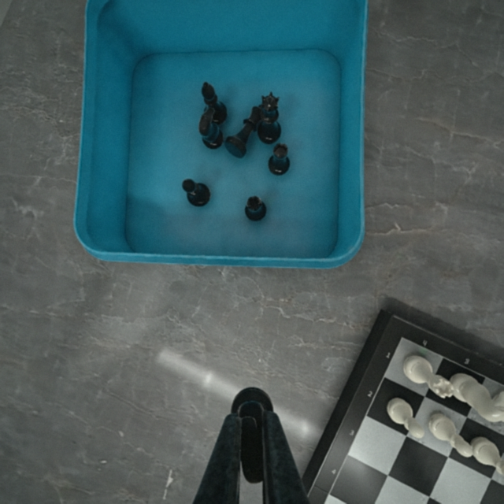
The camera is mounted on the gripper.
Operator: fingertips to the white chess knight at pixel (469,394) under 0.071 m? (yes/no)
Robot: no
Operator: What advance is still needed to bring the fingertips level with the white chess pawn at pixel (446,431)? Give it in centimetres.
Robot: Approximately 5.2 cm.
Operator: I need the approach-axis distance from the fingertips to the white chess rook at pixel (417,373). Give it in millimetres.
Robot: About 65 mm.
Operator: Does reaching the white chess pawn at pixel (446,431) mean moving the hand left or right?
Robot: Right, judging by the image.
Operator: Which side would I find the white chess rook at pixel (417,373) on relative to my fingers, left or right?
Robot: The white chess rook at pixel (417,373)? right.
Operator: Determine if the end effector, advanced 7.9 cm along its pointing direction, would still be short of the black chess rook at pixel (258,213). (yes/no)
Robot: yes
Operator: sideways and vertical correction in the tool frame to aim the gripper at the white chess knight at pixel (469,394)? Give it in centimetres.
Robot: It's 14.4 cm to the right and 4.8 cm down in the gripper's frame.
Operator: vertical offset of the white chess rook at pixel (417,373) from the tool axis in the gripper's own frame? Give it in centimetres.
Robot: The gripper's vertical error to the white chess rook at pixel (417,373), expressed in its own frame, is 3.9 cm down.
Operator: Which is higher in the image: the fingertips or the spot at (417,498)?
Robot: The fingertips are higher in the image.
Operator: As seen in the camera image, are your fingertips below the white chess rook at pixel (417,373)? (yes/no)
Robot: Yes.
